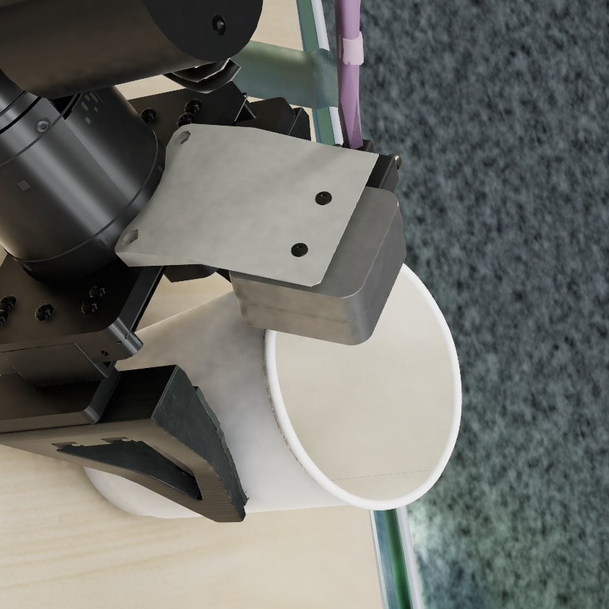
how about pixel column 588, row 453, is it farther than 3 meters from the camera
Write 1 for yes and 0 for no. 0
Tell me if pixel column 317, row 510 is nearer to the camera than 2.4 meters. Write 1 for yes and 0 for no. 1
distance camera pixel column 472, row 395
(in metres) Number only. 2.14
